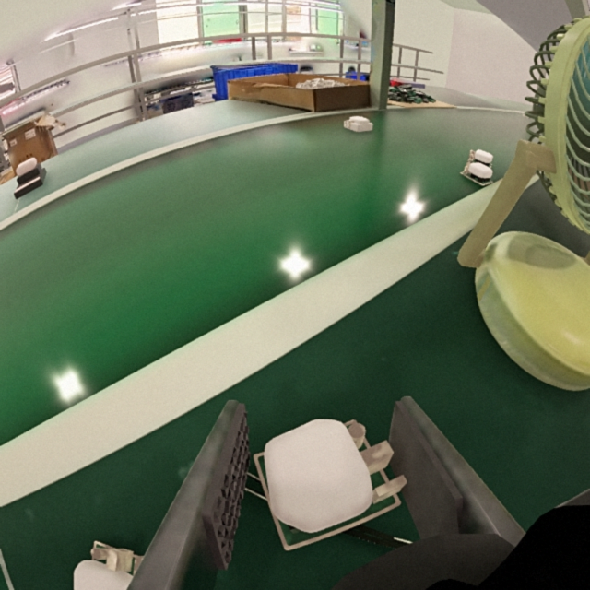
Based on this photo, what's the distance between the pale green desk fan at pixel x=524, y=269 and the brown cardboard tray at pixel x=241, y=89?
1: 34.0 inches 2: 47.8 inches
1
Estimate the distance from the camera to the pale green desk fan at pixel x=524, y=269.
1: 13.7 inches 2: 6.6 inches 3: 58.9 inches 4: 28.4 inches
2
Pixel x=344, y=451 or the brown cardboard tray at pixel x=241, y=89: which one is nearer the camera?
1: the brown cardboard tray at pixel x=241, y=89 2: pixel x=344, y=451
2
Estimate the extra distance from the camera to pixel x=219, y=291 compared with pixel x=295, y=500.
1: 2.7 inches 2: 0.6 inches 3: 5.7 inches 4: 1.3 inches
3
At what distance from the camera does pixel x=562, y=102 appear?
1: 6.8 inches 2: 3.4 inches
2
